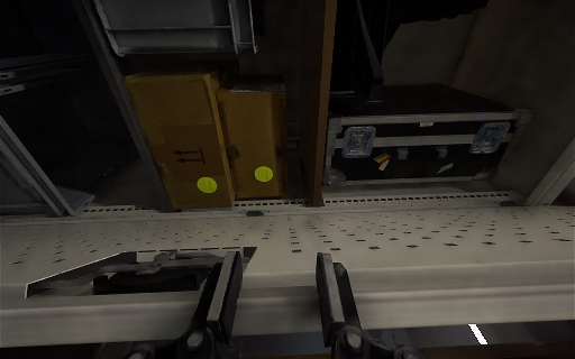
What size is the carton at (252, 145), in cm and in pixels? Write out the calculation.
True size ≈ 42.7 cm
Endpoints: (249, 75), (255, 197)
Size in the image = √((255 - 249)² + (197 - 75)²) = 122 px
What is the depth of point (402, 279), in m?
0.15
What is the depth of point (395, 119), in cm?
69.2
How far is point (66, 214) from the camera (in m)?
0.76
